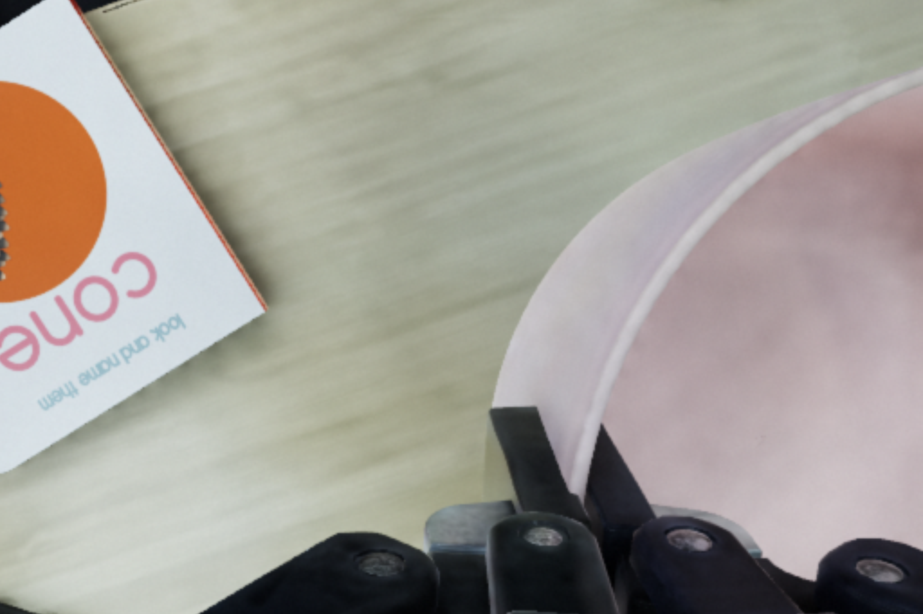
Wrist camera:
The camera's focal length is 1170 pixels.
How far are you from the white board book near (40, 325)? Measure from the fingertips.

About 18.1 centimetres

